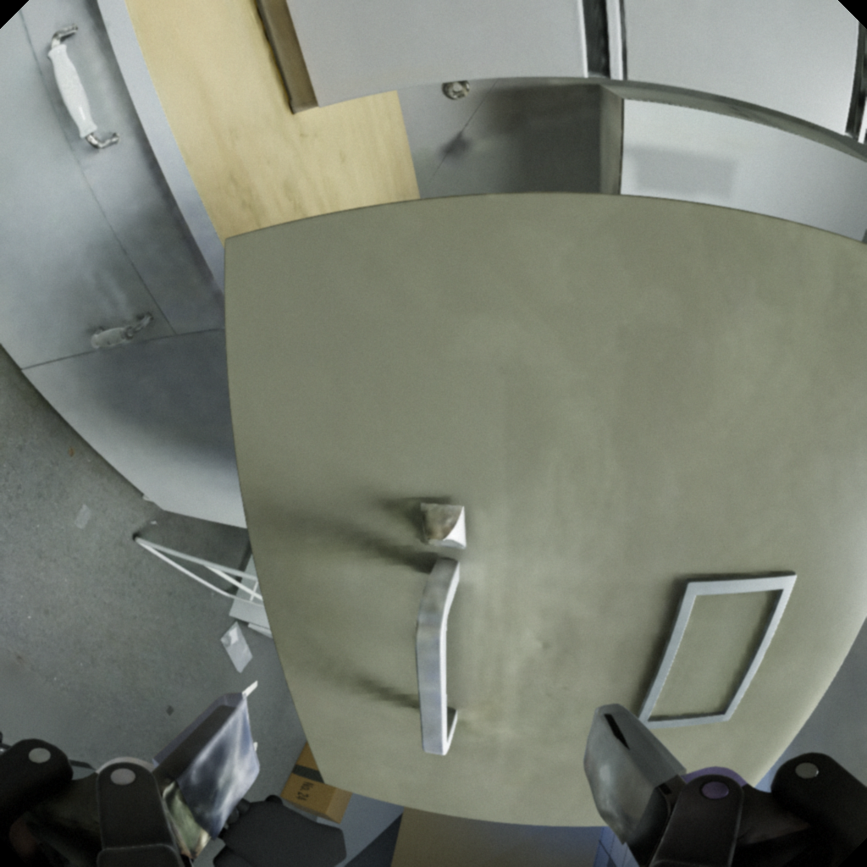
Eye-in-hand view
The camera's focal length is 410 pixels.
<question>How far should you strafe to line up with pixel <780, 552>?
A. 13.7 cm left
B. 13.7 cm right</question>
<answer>B.</answer>
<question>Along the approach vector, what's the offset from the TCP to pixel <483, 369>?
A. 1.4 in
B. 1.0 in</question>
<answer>B.</answer>
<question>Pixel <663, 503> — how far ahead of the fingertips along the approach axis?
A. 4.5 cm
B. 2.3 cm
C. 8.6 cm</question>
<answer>B.</answer>
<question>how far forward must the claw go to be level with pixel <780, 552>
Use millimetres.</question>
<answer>16 mm</answer>
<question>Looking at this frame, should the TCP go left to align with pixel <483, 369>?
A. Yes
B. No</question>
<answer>B.</answer>
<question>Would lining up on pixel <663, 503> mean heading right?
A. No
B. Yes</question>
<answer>B.</answer>
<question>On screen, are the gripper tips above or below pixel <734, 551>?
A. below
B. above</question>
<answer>A.</answer>
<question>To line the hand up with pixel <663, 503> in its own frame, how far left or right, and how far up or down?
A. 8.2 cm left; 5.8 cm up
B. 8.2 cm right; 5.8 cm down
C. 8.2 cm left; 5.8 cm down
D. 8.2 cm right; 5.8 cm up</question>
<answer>D.</answer>
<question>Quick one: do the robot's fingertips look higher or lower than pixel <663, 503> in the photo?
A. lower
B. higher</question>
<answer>A.</answer>
